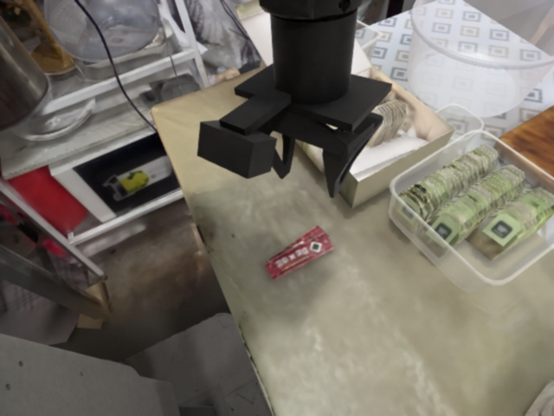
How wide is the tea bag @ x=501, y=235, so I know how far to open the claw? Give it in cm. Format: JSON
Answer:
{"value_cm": 5.4}
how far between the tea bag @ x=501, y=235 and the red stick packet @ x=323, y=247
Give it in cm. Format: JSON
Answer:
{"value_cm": 20.0}
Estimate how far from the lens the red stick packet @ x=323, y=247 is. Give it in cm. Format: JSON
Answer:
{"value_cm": 42.2}
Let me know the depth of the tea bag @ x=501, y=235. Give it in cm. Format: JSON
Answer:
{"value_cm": 37.5}
